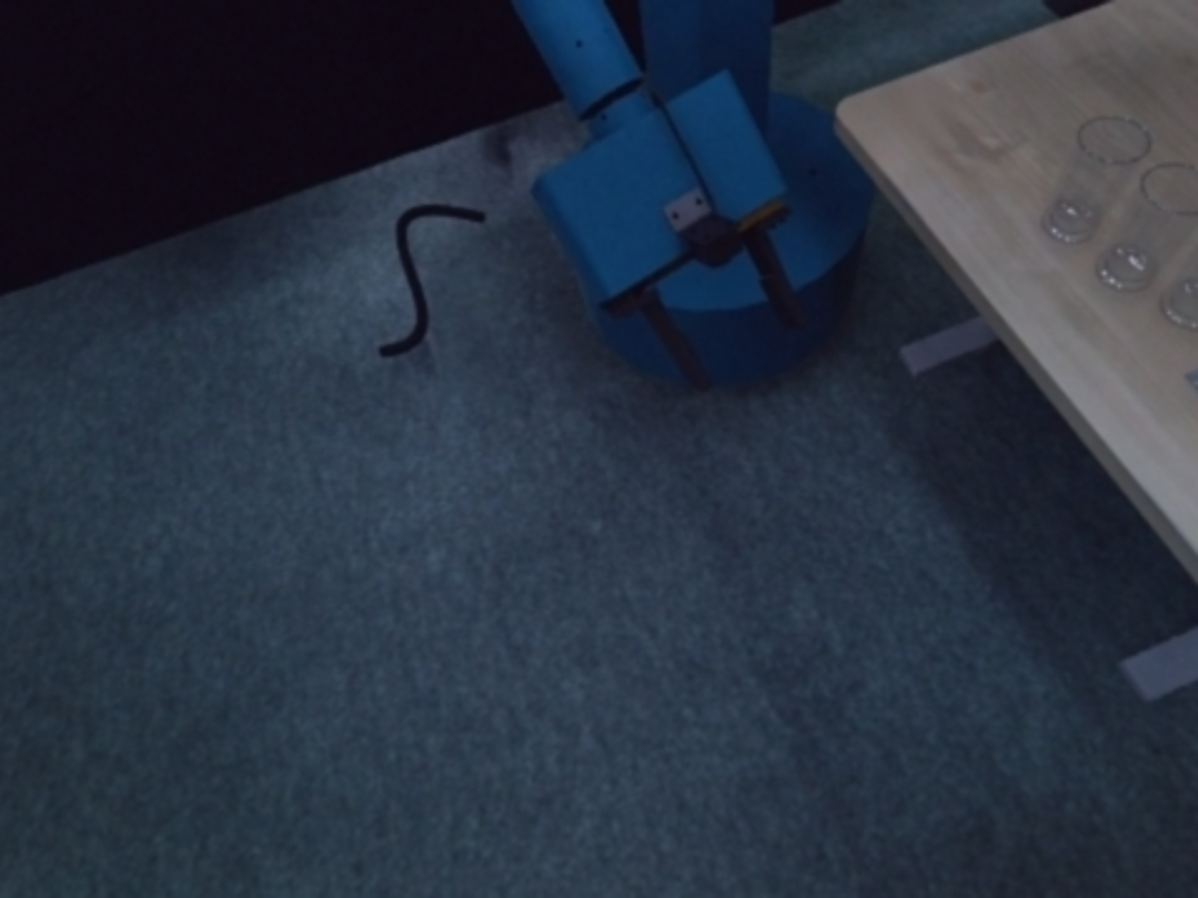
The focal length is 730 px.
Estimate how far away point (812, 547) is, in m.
1.26
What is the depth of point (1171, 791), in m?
1.04
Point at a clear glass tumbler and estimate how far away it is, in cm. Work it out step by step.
Pixel: (1144, 220)
Edge pixels: (1125, 205), (1180, 247)
Size in the image = √((1180 − 1125)² + (247 − 205)²) = 69 px
Physical size ≈ 6.2 cm
Distance from the camera = focal length × physical size / size in the image = 730 × 6.2 / 69 = 65.6 cm
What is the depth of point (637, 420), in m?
1.42
